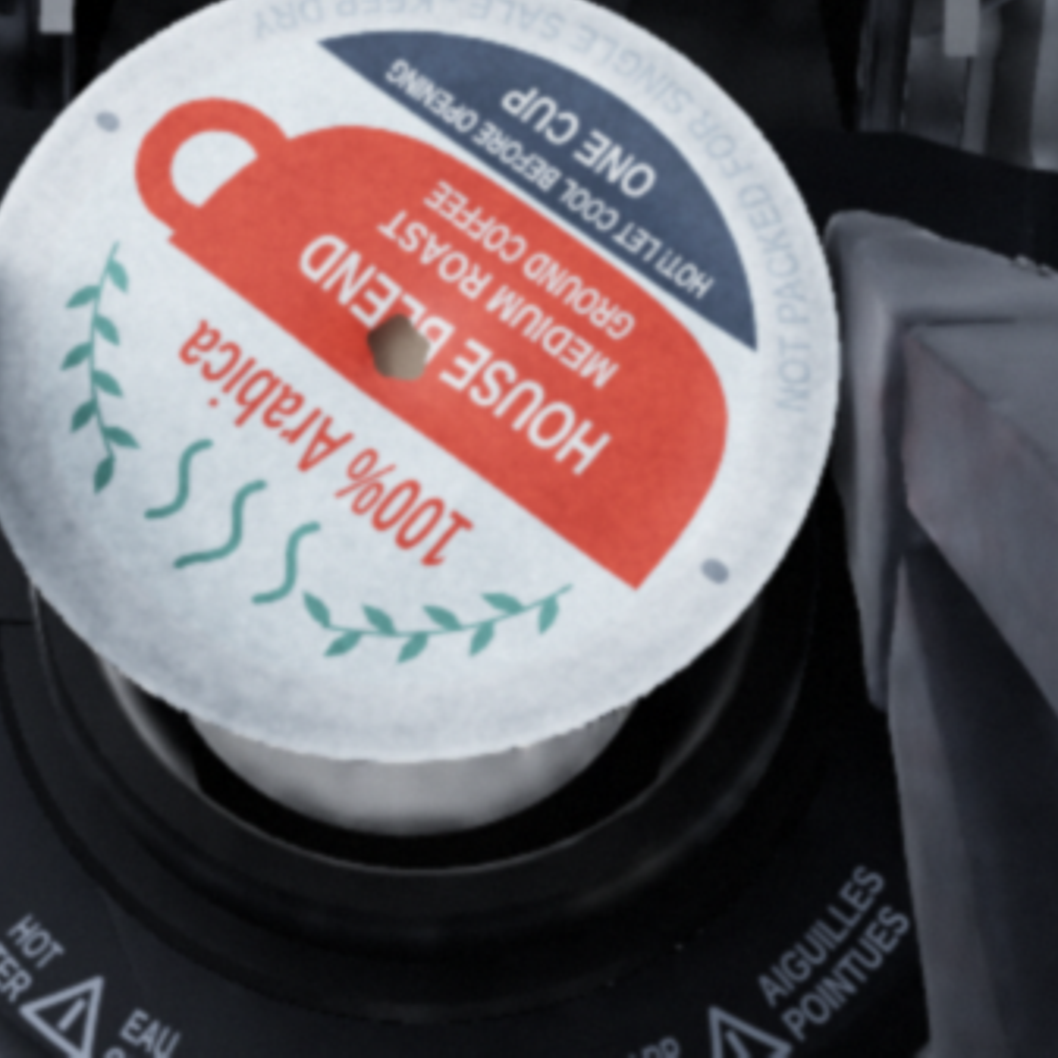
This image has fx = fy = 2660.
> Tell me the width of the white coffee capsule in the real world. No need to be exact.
5 cm
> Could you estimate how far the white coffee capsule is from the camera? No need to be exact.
15 cm
